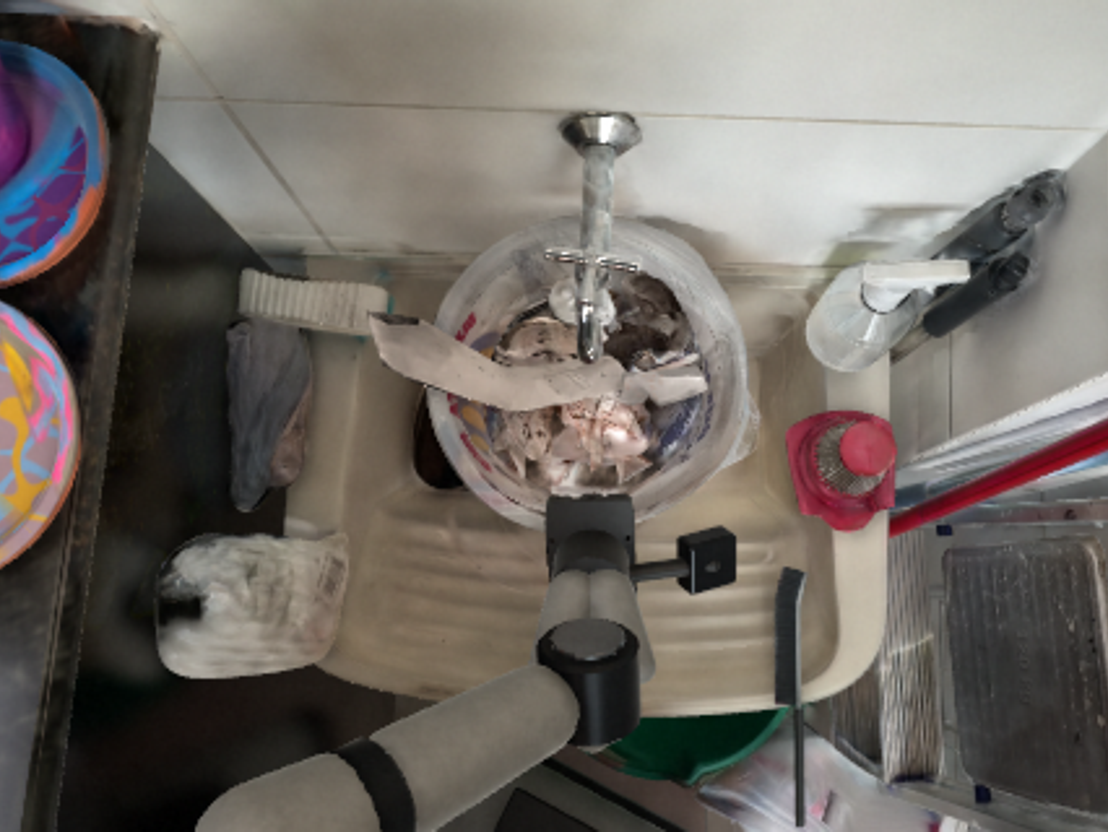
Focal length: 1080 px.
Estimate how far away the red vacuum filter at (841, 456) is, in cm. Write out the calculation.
Physical span ≈ 11.4 cm
Edge pixels: (841, 410), (841, 533)
Apparent span = 533 - 410 = 123 px
Depth = focal length × physical span / apparent span = 1080 × 11.4 / 123 = 100.1 cm
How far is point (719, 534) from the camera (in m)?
0.810
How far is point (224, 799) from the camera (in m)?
0.529
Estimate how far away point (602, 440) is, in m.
0.936
